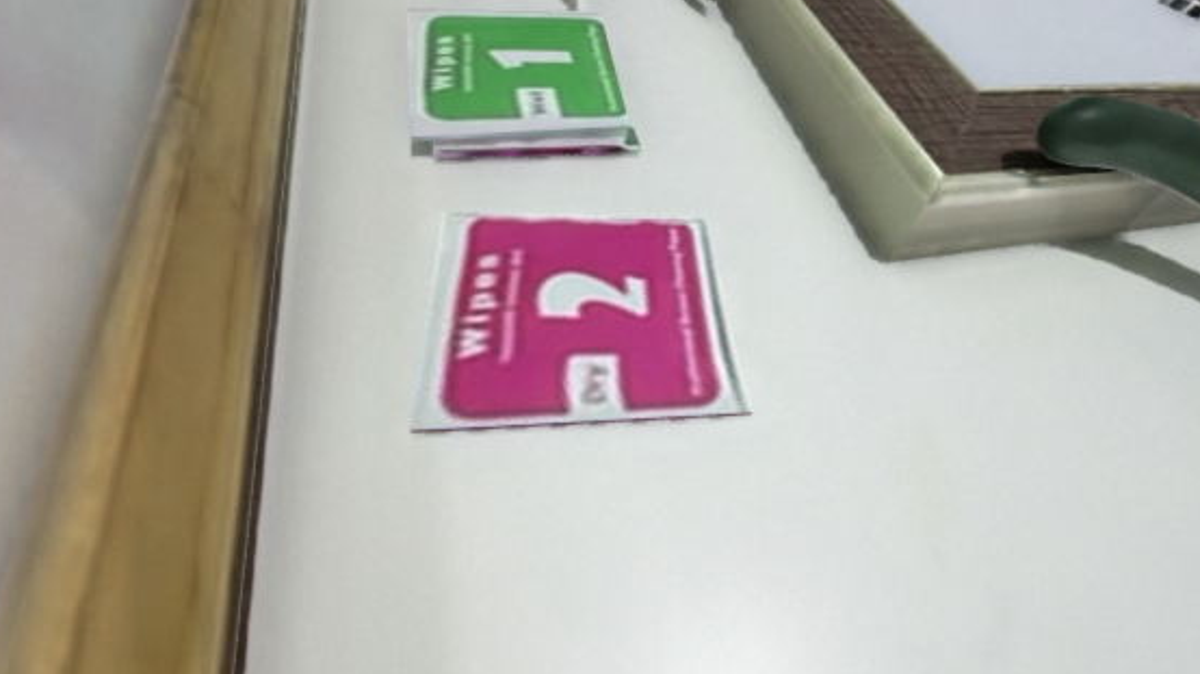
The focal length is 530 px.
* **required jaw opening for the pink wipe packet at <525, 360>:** 0.043 metres
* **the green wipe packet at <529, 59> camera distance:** 0.105 metres
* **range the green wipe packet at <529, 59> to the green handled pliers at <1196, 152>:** 0.115 metres
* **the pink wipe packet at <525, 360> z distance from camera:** 0.071 metres
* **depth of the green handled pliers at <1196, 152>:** 0.082 metres
